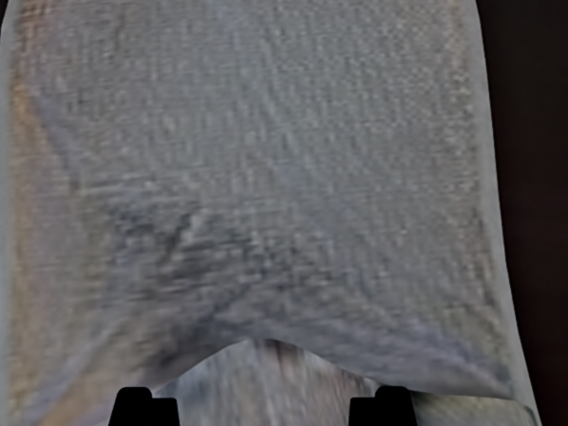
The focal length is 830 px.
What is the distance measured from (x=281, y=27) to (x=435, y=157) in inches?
2.00

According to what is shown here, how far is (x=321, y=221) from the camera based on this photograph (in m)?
0.17

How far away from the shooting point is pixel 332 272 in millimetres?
168

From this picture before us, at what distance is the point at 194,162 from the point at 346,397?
0.08 meters

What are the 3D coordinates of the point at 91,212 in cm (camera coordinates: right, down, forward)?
(-4.1, 0.0, 17.5)

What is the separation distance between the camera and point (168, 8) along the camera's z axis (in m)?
0.20

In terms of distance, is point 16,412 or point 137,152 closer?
point 16,412

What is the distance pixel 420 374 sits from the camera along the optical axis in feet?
0.52

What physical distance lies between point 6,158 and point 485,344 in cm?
11.0

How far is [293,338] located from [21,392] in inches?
2.05

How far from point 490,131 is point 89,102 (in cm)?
9.2

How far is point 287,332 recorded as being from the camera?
16.1cm

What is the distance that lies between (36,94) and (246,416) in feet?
0.38

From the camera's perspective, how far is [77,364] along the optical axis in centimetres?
15.7

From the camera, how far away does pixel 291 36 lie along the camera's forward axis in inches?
7.85

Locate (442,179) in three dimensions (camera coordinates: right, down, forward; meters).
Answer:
(0.034, -0.007, 0.179)

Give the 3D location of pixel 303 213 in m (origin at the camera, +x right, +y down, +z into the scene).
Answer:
(0.004, 0.000, 0.174)

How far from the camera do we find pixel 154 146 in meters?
0.18

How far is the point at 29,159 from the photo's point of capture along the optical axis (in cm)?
18.2

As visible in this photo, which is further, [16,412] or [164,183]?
[164,183]
